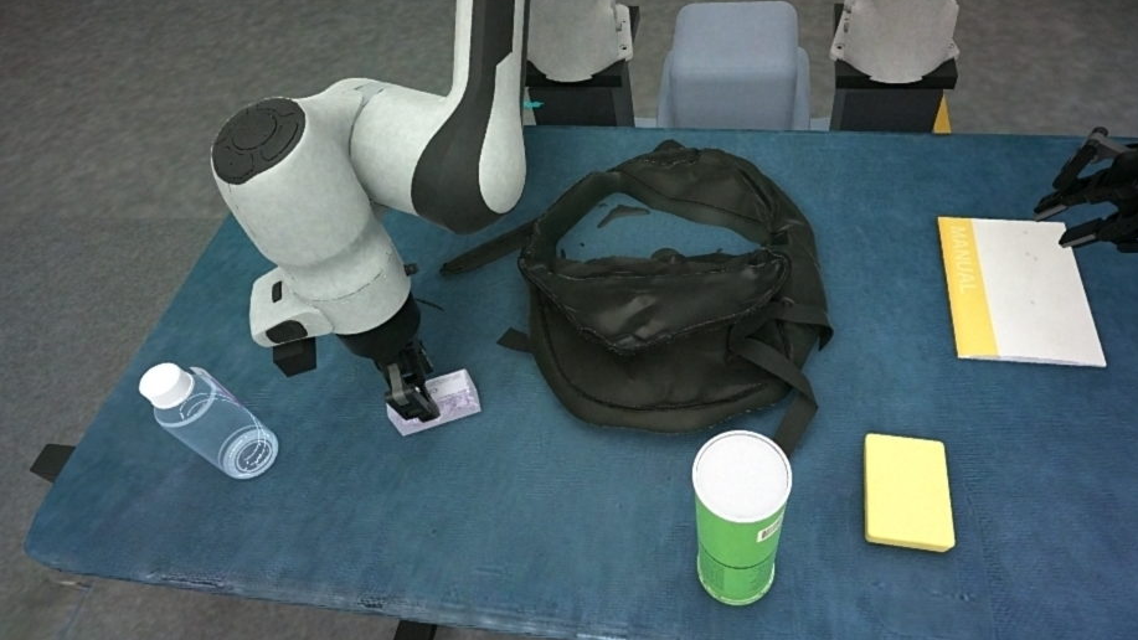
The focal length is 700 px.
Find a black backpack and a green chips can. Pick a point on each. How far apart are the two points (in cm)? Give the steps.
Black backpack: at (679, 376), depth ~ 74.1 cm
Green chips can: at (731, 566), depth ~ 54.7 cm
Offset across the image ~ 13.8 cm
Depth offset = 74.1 - 54.7 = 19.4 cm
Straight-line distance = sqrt(offset across the image**2 + depth offset**2) = sqrt(13.8**2 + 19.4**2) = 23.8 cm
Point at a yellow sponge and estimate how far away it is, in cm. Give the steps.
Location: (892, 481)
Edge pixels: (907, 437), (909, 546)
Span in the image = sqrt((909 - 907)**2 + (546 - 437)**2) = 109 px
Physical span ~ 10.4 cm
Depth = focal length * physical span / span in the image = 700 * 10.4 / 109 = 66.8 cm
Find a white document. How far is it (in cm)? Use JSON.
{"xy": [1044, 303], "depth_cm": 78.1}
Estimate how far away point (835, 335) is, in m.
0.789
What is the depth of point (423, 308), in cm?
87.1
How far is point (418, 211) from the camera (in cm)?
53.2
